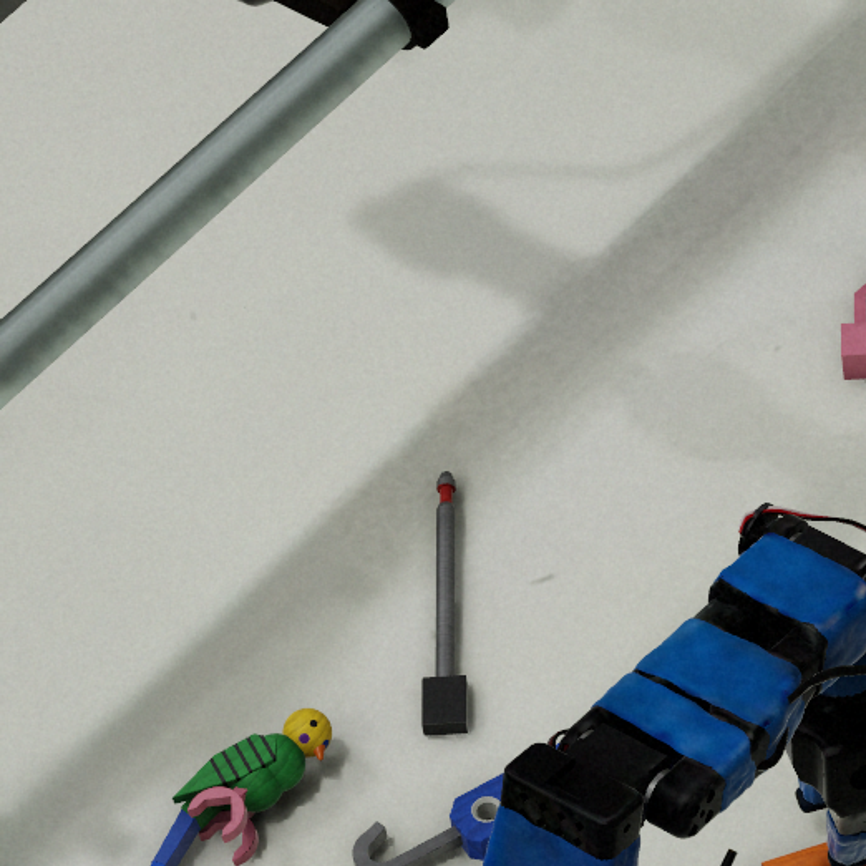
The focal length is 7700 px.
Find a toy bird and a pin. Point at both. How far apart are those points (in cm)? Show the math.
Toy bird: at (239, 797), depth: about 306.8 cm
Pin: at (453, 700), depth: about 311.5 cm
Offset across the image: about 9.0 cm
Depth offset = 311.5 - 306.8 = 4.7 cm
Straight-line distance = sqrt(offset across the image^2 + depth offset^2) = sqrt(9.0^2 + 4.7^2) = 10.2 cm
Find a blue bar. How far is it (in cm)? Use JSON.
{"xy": [473, 841], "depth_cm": 306.9}
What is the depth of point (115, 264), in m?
2.932
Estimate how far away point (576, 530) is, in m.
3.172
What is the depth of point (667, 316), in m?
3.234
